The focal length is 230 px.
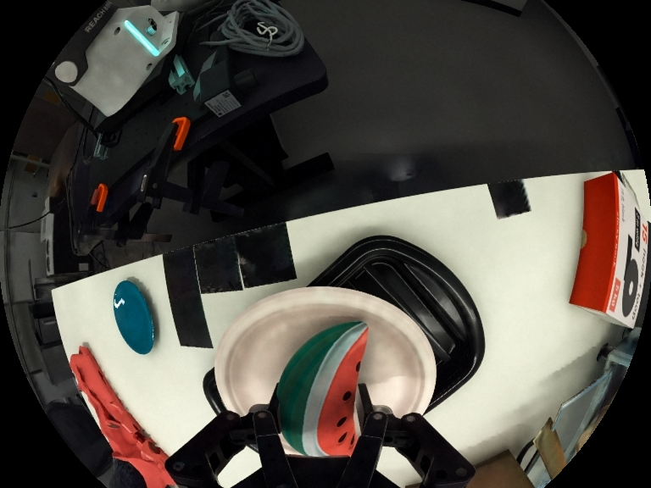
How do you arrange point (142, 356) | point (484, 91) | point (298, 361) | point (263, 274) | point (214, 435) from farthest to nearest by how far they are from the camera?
point (484, 91) → point (142, 356) → point (263, 274) → point (298, 361) → point (214, 435)

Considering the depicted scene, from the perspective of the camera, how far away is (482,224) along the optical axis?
0.167 meters

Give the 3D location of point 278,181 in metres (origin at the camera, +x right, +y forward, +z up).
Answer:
(-0.197, 0.908, 0.261)

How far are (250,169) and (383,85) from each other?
0.843 m

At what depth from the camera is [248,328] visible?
14.3cm

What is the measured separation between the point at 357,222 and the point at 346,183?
81.5 cm

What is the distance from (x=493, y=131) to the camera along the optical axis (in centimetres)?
86.3

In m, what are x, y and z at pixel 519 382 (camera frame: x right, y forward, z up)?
(0.219, 0.153, -0.157)

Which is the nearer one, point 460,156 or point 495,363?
point 495,363

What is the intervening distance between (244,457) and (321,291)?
281mm

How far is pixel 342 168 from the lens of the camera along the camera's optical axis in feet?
3.145

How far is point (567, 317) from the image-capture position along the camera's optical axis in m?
0.146

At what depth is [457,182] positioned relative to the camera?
2.924ft

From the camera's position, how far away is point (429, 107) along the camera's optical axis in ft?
2.990

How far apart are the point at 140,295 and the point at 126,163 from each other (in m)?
0.190

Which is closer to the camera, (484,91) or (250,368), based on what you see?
(250,368)

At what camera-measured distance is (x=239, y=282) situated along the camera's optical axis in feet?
0.630
